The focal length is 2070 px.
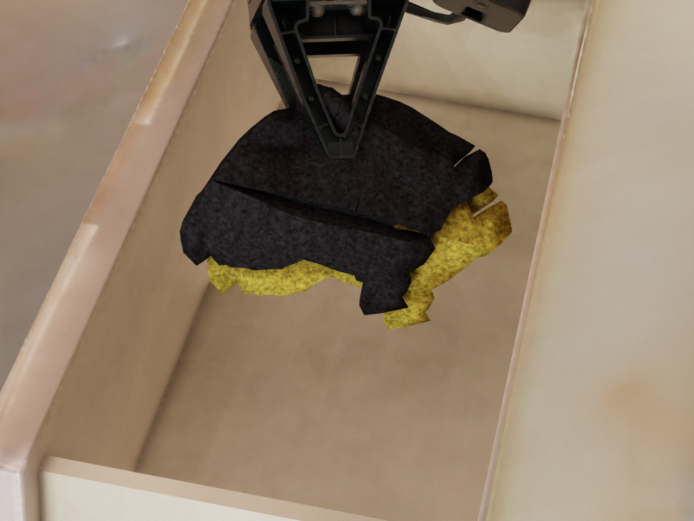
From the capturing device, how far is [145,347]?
1.123m

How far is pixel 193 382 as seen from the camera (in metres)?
1.212

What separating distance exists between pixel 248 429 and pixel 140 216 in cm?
18.4

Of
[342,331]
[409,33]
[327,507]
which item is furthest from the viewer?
[409,33]

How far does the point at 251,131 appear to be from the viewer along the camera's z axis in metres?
0.974

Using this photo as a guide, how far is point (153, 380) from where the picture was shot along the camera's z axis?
116.2cm

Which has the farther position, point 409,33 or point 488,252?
point 409,33

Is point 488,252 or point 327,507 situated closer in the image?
point 488,252

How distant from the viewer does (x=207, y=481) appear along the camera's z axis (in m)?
1.152

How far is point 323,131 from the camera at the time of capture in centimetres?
96.8

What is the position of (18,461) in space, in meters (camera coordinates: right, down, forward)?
(-0.145, 0.088, 0.910)

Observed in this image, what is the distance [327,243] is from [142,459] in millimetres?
252

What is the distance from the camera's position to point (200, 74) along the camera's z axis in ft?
3.752

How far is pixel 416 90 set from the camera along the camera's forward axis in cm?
144.4

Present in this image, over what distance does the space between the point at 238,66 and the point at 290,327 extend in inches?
6.35

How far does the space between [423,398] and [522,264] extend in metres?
0.144

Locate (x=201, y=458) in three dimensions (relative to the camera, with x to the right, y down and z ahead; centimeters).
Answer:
(-8.2, 11.2, 116.5)

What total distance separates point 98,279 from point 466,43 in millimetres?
481

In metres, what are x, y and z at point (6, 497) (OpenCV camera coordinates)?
(-0.151, 0.105, 0.916)

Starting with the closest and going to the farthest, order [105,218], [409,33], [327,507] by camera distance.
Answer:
1. [105,218]
2. [327,507]
3. [409,33]

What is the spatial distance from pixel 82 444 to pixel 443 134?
0.233 metres

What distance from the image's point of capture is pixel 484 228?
982mm

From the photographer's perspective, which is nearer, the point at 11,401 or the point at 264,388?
the point at 11,401
